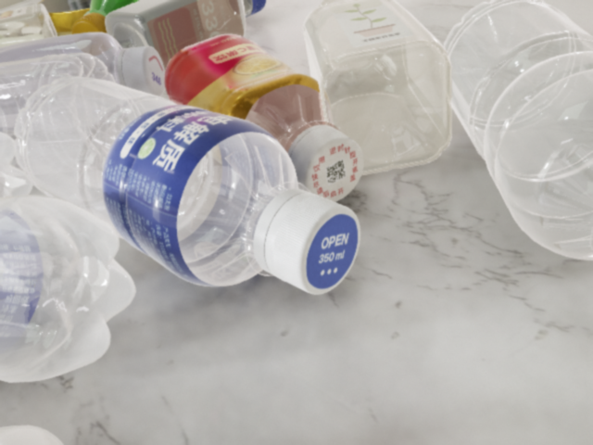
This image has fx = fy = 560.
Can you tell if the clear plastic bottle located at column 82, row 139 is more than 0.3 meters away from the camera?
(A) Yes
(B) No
(B)
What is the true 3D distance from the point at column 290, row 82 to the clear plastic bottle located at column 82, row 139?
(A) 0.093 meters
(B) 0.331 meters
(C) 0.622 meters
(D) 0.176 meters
(A)
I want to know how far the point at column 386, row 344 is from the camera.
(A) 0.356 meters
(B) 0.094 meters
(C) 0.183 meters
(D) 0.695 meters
(C)
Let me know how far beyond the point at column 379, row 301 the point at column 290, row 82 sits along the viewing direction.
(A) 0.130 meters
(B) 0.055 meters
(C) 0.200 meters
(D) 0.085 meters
(B)
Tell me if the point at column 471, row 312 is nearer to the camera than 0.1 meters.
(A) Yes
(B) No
(B)
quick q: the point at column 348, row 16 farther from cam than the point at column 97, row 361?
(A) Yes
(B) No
(A)
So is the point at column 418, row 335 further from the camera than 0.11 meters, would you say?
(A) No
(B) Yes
(B)
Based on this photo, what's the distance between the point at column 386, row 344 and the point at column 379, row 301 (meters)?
0.020 meters
